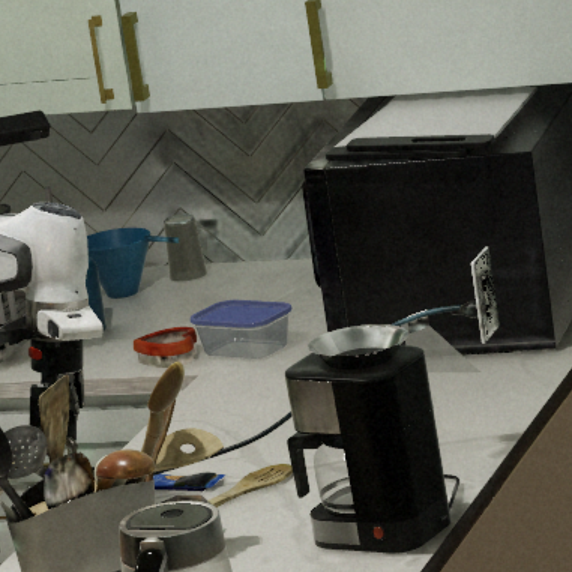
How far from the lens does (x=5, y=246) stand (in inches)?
186.21

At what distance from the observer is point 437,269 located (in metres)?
5.37

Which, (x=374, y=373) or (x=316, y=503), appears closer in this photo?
(x=374, y=373)

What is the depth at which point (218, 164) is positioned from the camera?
6.11 metres

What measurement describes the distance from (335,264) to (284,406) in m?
0.26

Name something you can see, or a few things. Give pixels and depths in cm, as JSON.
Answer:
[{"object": "wooden spatula", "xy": [57, 433], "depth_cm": 449.7}, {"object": "glass coffee pot", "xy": [331, 452], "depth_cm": 462.7}, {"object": "utensil", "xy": [75, 479], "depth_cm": 451.6}]

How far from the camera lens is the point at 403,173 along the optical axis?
5338 millimetres

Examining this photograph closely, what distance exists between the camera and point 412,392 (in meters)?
4.58

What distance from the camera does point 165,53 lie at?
18.805 feet

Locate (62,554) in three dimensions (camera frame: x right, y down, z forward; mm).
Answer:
(-298, 358, 4547)

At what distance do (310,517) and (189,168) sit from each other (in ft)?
4.79

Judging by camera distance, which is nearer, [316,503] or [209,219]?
[316,503]

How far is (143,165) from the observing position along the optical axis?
616.3cm

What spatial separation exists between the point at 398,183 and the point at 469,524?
78.5cm

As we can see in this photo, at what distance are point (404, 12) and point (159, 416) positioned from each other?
1.26 metres

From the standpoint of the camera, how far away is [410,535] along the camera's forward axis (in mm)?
4594

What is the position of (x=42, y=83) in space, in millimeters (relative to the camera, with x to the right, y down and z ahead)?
(-415, -346, 5810)

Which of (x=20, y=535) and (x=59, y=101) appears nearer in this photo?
(x=20, y=535)
